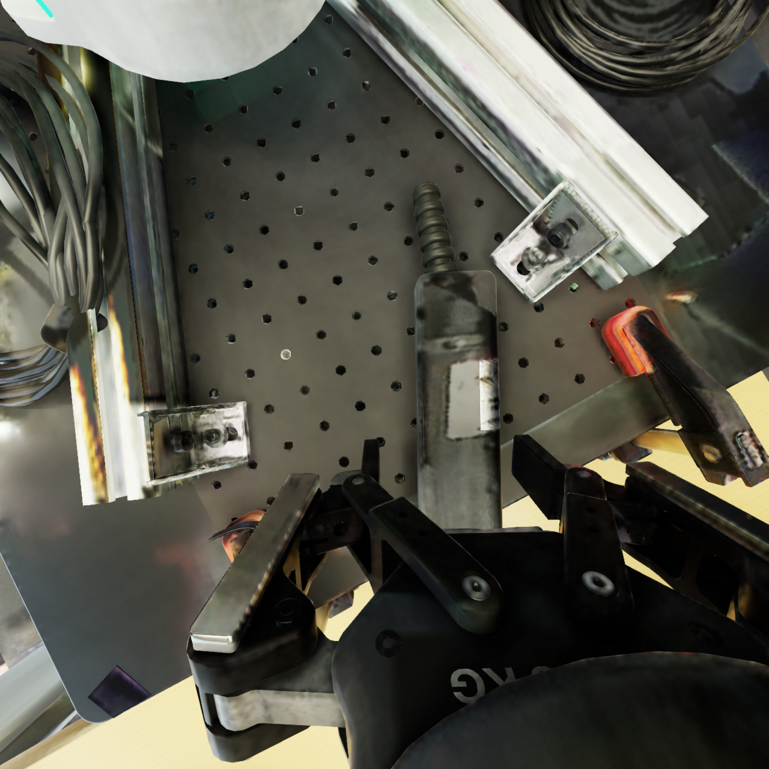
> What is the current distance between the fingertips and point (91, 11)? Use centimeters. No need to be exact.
25 centimeters
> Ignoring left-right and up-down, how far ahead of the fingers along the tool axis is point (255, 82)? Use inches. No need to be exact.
4 inches
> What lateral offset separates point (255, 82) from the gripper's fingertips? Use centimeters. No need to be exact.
left: 11 centimeters
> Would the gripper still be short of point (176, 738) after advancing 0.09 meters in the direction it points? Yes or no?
no
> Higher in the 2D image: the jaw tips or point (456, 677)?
the jaw tips
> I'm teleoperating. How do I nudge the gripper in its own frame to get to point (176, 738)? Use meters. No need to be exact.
left: 0.22 meters, down: 0.31 meters, forward: 0.06 meters
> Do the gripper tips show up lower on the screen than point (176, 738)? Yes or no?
no
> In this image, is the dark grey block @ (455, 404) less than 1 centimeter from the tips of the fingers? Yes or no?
no
